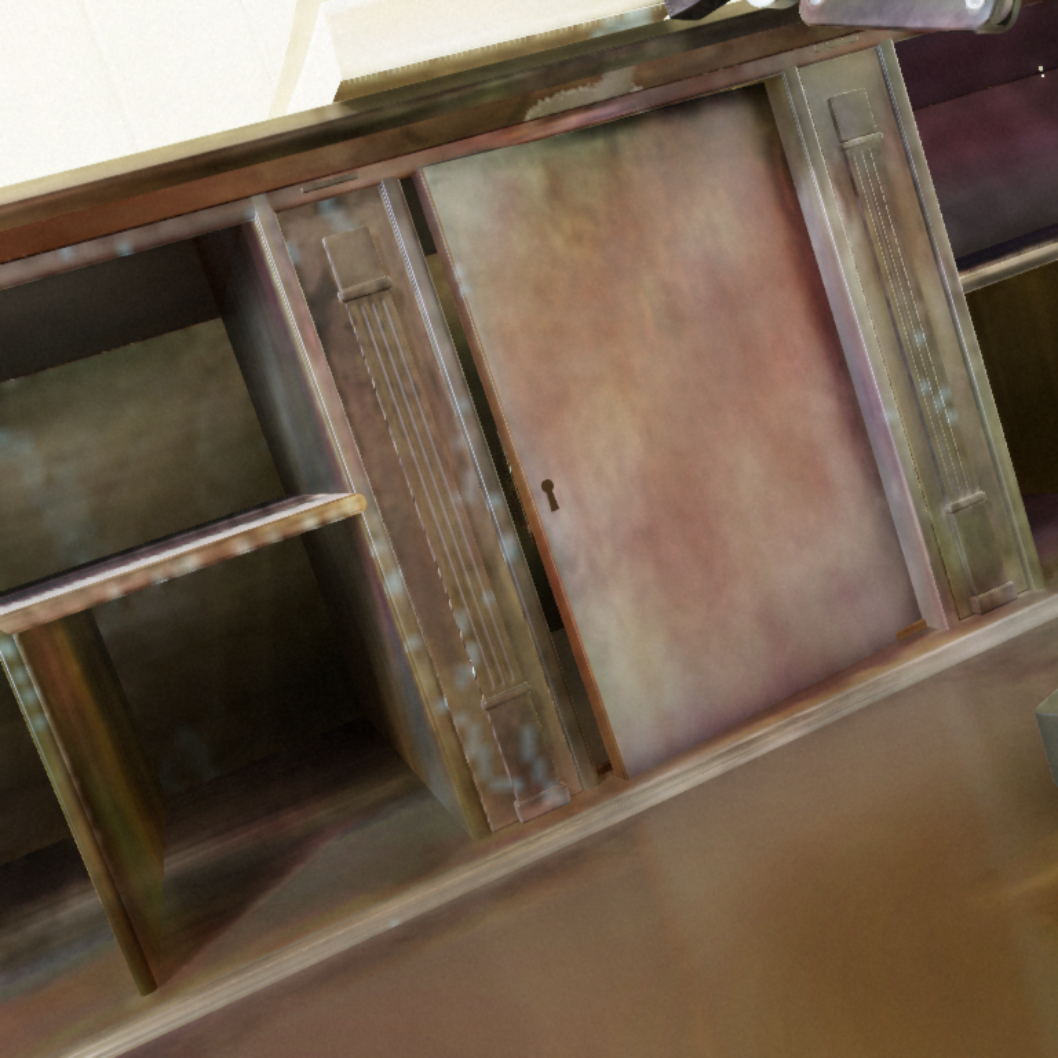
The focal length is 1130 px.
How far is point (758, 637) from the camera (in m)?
0.424
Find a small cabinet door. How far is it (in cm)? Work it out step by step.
Position in the image: (616, 310)
Endpoints: (587, 128), (765, 708)
Size in pixels = √((765 - 587)² + (708 - 128)²) = 607 px
Real size ≈ 22.2 cm
Distance = focal length × real size / size in pixels = 1130 × 22.2 / 607 = 41.3 cm
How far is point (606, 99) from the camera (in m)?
0.394
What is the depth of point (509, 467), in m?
0.394
